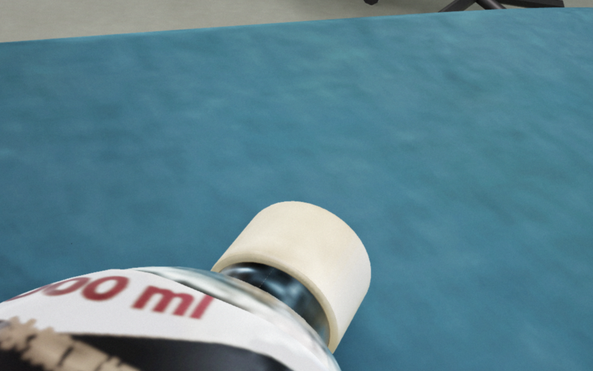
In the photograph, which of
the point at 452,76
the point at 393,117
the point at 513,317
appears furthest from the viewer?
the point at 452,76

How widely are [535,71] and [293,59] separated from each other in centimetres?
11.1

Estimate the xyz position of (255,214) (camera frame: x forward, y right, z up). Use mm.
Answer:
(238, -13, -9)

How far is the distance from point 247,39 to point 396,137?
0.292 ft

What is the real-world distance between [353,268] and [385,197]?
0.096m

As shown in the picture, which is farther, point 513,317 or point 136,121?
point 136,121

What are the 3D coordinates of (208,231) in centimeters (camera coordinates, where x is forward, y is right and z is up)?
(22.8, -2.6, -1.3)

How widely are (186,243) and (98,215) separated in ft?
0.092

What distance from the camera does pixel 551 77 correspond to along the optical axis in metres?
0.343

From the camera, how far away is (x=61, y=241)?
0.712ft

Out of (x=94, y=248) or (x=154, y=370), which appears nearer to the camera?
(x=154, y=370)

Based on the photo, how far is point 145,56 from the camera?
31.1 cm

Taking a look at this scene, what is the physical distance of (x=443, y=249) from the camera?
0.235m

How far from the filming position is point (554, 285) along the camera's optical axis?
228 millimetres

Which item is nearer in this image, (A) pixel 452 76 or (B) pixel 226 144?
(B) pixel 226 144

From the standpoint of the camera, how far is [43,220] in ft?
0.732

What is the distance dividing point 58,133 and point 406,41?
16.8cm

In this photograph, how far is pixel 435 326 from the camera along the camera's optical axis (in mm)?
208

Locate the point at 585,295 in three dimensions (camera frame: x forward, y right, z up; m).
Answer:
(0.226, 0.085, -0.032)

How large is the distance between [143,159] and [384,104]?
0.101 meters

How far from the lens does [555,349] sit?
0.207 metres

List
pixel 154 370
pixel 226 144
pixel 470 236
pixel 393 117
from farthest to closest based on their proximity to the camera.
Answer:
pixel 393 117
pixel 226 144
pixel 470 236
pixel 154 370

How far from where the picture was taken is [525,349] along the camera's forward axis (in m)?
0.205
